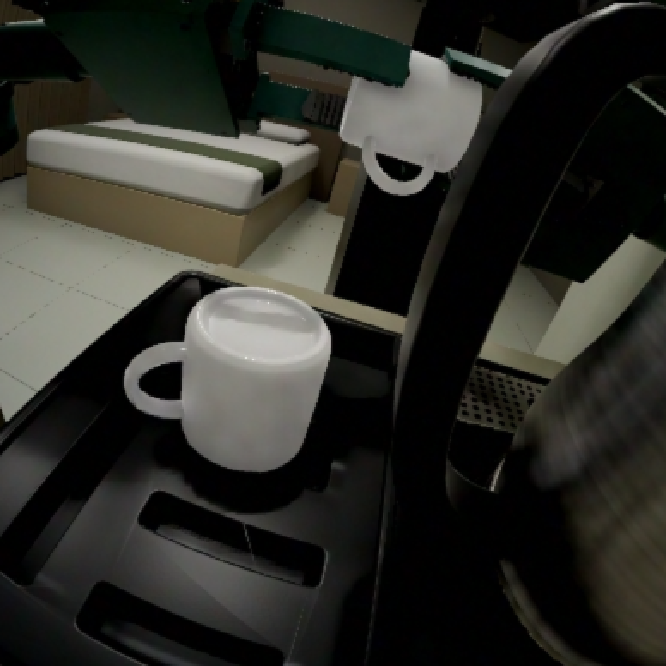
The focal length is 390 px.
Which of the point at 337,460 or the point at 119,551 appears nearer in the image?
the point at 119,551

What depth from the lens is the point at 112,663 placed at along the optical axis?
3.35 inches

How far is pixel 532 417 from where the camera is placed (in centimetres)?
13.8

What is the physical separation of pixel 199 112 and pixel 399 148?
0.424 ft

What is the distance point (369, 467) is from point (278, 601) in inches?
3.40

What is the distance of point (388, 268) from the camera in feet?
2.000

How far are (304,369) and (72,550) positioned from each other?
0.393ft

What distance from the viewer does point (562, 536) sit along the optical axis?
95mm

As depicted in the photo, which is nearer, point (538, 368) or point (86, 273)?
point (538, 368)

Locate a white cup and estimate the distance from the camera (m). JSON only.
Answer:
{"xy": [249, 375], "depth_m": 0.143}

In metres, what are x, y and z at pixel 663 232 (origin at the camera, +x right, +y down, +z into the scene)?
(0.251, -0.069, 0.218)

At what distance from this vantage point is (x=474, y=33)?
429mm

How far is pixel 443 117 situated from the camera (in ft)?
0.571

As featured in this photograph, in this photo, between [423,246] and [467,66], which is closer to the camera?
[467,66]

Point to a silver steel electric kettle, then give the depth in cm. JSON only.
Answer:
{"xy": [622, 443], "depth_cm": 8.9}

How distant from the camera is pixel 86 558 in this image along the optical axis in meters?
0.113

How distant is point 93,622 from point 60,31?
0.838 ft

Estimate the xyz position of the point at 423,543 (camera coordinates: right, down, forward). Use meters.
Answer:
(0.041, 0.098, 0.163)

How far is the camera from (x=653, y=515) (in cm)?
7.3
